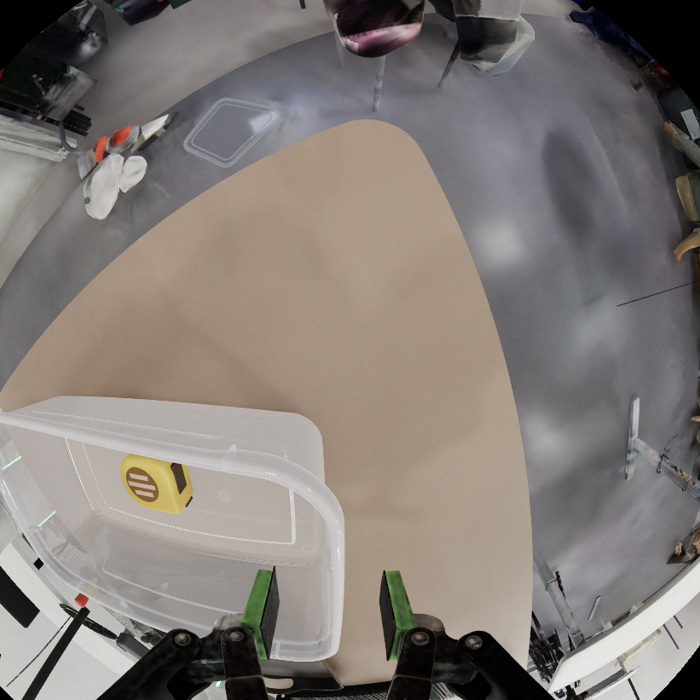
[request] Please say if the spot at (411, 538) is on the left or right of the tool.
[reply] Right.
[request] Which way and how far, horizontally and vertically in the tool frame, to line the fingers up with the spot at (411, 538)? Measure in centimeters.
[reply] Right 7.6 centimeters / down 6.5 centimeters.
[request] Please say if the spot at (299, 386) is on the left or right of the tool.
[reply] Left.
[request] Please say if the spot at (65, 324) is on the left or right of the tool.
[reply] Left.
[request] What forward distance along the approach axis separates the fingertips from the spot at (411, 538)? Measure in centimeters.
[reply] Around 13.1 centimeters.
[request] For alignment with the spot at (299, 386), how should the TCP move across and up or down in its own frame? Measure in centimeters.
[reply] Left 2.2 centimeters / up 8.3 centimeters.
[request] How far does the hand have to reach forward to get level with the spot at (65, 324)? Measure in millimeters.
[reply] Around 109 millimeters.
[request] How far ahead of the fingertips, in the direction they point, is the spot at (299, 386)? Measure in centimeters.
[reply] Around 10.6 centimeters.
